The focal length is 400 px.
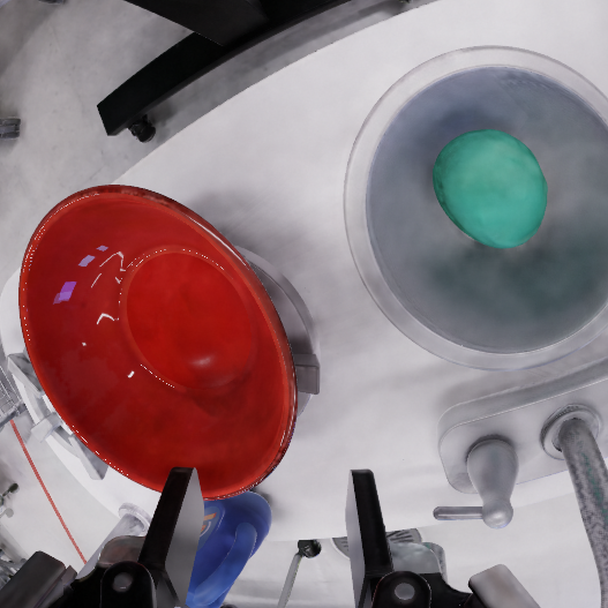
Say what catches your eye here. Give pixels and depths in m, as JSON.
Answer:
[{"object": "toy tap knob", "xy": [500, 478], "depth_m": 0.167}, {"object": "red bowl", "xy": [124, 378], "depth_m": 0.222}, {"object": "green ball", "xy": [481, 192], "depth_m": 0.175}]

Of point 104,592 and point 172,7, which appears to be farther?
point 172,7

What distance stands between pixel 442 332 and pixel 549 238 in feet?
0.32

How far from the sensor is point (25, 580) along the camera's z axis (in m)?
0.06

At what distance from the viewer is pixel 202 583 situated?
0.652 feet

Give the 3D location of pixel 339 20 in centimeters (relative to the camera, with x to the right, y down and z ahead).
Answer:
(5.7, -44.6, 51.9)

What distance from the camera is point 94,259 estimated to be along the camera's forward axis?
0.19m

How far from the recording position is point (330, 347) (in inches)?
8.69

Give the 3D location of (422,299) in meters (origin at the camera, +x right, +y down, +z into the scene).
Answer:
(0.067, -0.003, 0.220)

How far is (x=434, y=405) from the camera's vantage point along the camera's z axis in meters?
0.21

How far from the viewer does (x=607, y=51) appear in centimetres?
12.8

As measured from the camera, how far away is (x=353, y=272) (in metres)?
0.20

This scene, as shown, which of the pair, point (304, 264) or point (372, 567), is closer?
point (372, 567)

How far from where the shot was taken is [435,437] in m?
0.22

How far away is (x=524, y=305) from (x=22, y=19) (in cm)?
117.9

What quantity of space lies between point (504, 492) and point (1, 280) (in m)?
1.25

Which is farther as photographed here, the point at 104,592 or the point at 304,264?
the point at 304,264

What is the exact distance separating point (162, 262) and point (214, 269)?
0.103ft
